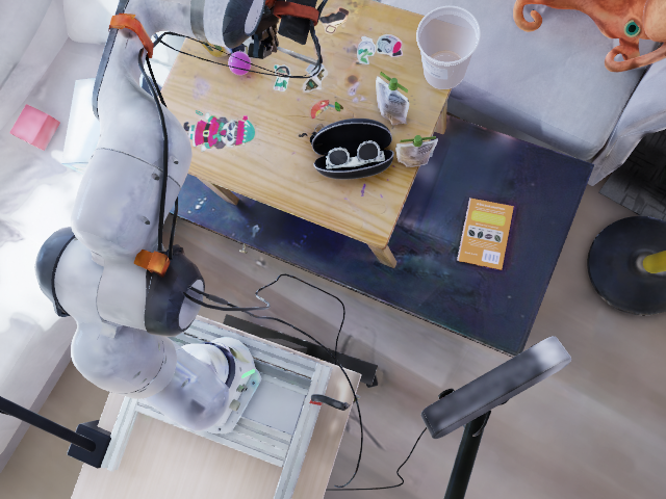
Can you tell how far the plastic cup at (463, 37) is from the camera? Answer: 109.2 centimetres.
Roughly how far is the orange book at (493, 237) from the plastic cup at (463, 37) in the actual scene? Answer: 67.0 centimetres.
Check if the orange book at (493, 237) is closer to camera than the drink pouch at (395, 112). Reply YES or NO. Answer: NO.
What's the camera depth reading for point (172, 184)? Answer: 66.3 centimetres.
